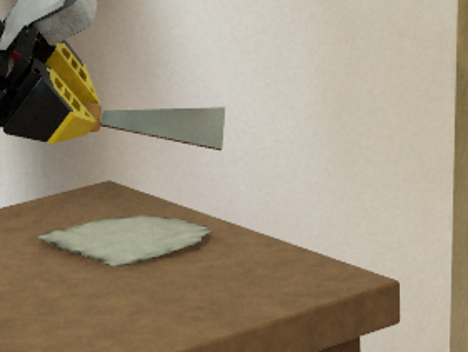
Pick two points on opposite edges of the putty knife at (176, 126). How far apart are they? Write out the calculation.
True size ≈ 10.4 cm
Edges: (95, 124), (223, 128)
Apparent size = √((223 - 95)² + (128 - 124)²) = 128 px
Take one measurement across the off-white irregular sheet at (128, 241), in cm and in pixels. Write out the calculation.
True size ≈ 11.9 cm
Edges: (43, 241), (199, 241)
Apparent size = 199 - 43 = 156 px
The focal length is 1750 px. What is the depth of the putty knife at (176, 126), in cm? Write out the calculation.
Depth = focal length × true size / apparent size = 1750 × 10.4 / 128 = 142.2 cm
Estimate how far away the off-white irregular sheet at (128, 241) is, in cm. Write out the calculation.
Depth = focal length × true size / apparent size = 1750 × 11.9 / 156 = 133.5 cm
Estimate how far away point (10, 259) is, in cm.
129.7
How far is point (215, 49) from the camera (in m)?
1.83
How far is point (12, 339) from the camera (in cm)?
114.0
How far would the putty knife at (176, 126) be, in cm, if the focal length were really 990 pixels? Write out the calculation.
Depth = focal length × true size / apparent size = 990 × 10.4 / 128 = 80.4 cm
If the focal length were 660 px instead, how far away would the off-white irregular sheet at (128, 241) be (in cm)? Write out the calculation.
Depth = focal length × true size / apparent size = 660 × 11.9 / 156 = 50.3 cm
